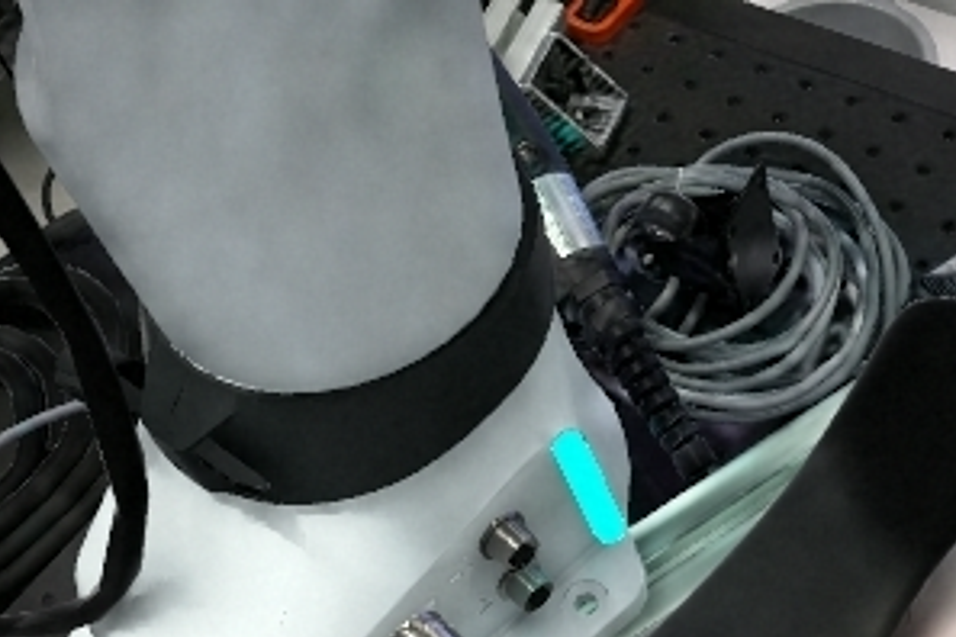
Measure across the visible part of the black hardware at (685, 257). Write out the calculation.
Actual span ~ 6.2 cm
Opposite edges: (637, 272), (775, 232)
Apparent span = sqrt((775 - 637)**2 + (272 - 232)**2) = 144 px
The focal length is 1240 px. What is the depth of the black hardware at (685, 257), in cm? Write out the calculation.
Distance = focal length * actual span / apparent span = 1240 * 6.2 / 144 = 53.4 cm
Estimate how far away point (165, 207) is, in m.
0.27
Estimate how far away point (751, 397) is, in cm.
50.7
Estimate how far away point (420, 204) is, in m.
0.29
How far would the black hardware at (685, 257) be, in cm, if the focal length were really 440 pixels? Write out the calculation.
Distance = focal length * actual span / apparent span = 440 * 6.2 / 144 = 18.9 cm
